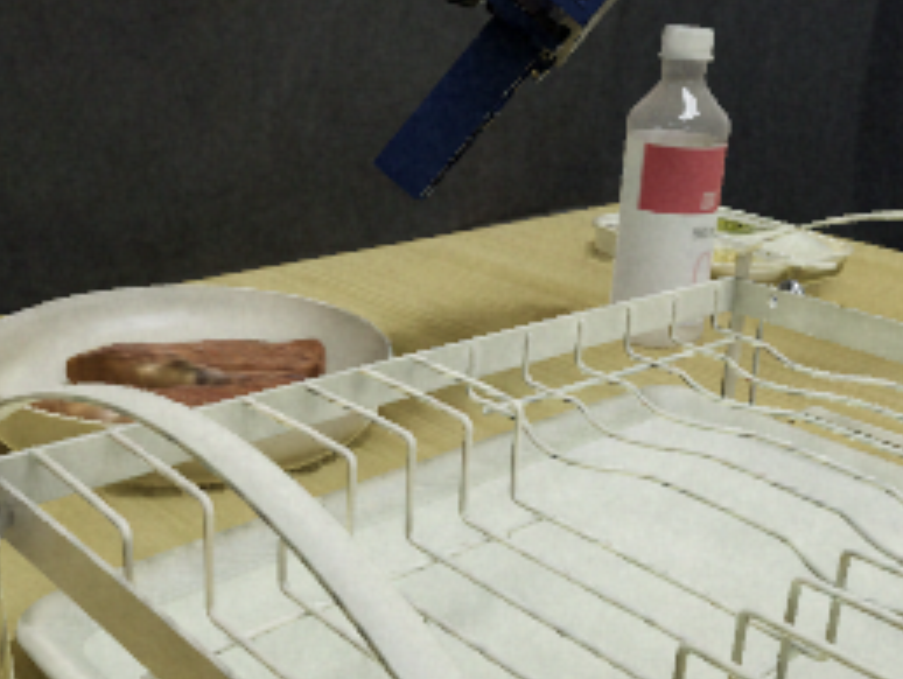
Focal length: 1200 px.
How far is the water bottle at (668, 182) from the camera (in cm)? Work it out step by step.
Physical size ≈ 5.9 cm
Edges: (623, 178), (720, 188)
Size in pixels = √((720 − 623)² + (188 − 178)²) = 98 px
Depth = focal length × physical size ÷ size in pixels = 1200 × 5.9 ÷ 98 = 72.2 cm
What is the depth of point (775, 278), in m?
0.886
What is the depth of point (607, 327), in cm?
55.6
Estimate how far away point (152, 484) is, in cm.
53.7
